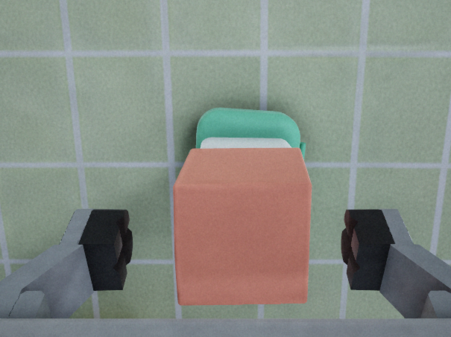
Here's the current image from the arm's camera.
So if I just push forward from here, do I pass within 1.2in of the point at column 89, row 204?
No
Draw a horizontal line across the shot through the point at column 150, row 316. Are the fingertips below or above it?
Above
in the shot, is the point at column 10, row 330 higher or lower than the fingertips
Lower
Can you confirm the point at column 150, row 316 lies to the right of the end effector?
No
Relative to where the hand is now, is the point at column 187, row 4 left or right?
Left
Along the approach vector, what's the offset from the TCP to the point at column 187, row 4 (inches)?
3.0in
